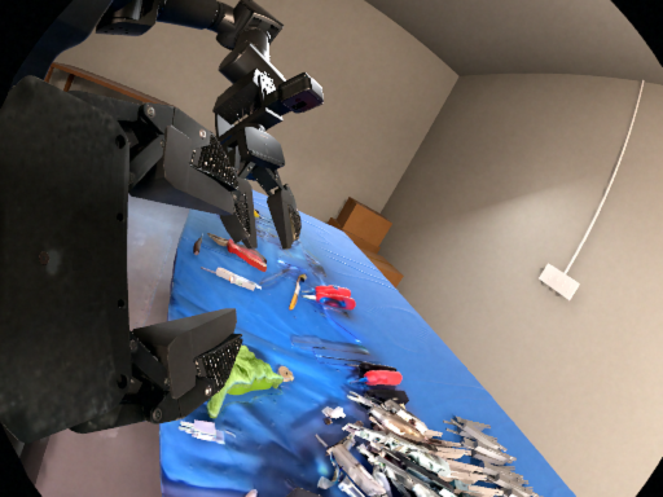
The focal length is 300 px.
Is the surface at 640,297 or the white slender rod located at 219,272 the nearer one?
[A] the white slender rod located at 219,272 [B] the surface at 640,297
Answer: [A] the white slender rod located at 219,272
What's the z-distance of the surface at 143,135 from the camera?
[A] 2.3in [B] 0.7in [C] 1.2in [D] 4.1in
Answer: [D] 4.1in
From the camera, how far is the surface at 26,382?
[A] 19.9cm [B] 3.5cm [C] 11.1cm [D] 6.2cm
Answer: [B] 3.5cm
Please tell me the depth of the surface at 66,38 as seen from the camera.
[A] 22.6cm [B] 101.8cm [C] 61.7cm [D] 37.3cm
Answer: [A] 22.6cm
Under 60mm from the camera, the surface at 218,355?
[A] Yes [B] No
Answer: [B] No
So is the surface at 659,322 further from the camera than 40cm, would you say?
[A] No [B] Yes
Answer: [B] Yes
